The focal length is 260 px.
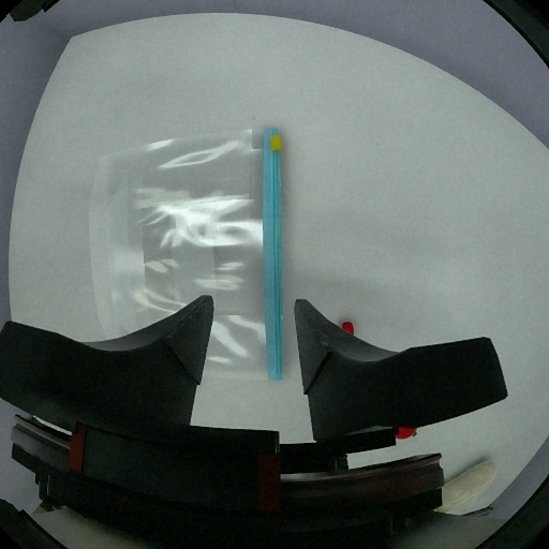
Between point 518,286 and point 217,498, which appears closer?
point 217,498

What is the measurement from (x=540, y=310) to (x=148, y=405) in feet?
1.419

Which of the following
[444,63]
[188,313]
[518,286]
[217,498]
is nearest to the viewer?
[217,498]

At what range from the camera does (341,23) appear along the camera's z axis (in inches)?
7.00

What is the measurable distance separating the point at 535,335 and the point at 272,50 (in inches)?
19.07

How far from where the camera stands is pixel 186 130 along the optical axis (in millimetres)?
210

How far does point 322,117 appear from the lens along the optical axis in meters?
0.202

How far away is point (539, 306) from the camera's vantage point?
213mm

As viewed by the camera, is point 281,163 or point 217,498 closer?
point 217,498

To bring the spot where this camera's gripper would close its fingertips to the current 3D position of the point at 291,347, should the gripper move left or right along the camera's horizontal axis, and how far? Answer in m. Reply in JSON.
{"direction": "right", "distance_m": 0.028}

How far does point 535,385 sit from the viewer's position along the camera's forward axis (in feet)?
0.760

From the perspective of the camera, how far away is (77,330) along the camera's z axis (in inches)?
10.02

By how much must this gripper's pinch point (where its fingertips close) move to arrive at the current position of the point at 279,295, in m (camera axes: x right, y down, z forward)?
(0.016, 0.005, 0.057)

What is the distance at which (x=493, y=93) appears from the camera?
0.573ft

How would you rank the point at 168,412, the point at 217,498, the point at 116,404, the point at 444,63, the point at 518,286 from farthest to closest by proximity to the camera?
the point at 518,286 > the point at 444,63 > the point at 168,412 > the point at 116,404 > the point at 217,498

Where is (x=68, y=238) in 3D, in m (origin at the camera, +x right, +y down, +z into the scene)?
(-0.247, -0.043, 0.236)

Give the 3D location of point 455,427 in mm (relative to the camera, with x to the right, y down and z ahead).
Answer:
(248, 210, 247)

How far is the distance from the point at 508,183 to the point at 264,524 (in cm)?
34.9

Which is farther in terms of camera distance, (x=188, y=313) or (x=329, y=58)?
(x=329, y=58)

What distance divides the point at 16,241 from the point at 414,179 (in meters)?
0.520

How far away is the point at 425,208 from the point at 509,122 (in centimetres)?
19.5

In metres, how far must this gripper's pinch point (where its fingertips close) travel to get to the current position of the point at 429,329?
0.196

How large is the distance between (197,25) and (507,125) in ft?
1.271

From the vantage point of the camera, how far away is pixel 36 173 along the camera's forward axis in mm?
225

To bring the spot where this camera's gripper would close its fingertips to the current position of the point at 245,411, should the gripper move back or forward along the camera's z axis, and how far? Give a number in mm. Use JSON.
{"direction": "forward", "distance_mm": 111}

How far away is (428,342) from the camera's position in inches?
9.04

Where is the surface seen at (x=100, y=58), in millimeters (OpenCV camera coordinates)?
(-230, -285, 195)
